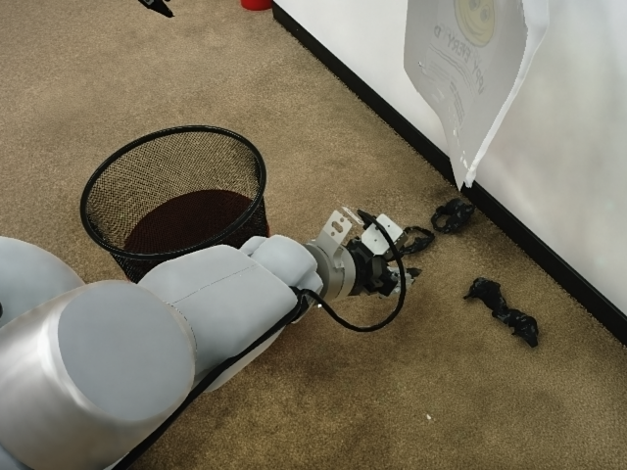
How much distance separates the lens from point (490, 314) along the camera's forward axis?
901mm

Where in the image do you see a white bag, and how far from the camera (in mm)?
[485, 42], 747 mm

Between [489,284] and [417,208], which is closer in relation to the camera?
[489,284]

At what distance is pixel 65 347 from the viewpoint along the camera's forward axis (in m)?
0.282

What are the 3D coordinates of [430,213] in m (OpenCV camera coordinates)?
(0.204, -0.037, 1.049)

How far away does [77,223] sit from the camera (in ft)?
3.713

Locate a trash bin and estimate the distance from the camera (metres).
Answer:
(203, 213), 0.945 metres

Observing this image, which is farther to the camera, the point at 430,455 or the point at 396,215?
the point at 396,215

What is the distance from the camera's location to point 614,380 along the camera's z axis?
811 mm

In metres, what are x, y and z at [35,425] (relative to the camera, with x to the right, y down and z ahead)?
(-0.126, 0.086, 0.275)

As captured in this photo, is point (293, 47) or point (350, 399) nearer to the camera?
point (350, 399)

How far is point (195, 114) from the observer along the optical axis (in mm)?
1319

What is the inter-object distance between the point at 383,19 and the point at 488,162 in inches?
13.03

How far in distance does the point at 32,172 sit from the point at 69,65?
40.0 centimetres

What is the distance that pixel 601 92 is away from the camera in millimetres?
704

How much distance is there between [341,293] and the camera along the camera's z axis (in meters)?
0.716

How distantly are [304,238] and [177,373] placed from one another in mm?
714

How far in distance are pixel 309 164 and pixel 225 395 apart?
1.614 feet

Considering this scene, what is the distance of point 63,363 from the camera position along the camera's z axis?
27.6cm
